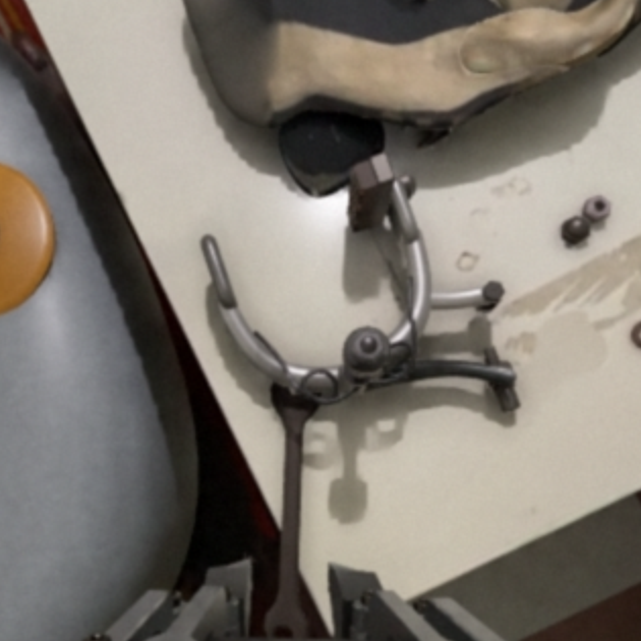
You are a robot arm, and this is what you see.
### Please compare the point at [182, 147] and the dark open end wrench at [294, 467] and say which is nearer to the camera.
dark open end wrench at [294, 467]

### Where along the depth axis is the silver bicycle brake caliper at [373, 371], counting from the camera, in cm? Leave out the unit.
21.1

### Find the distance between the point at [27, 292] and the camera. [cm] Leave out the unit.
33.5

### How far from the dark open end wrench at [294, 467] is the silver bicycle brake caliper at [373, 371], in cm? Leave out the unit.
7.1

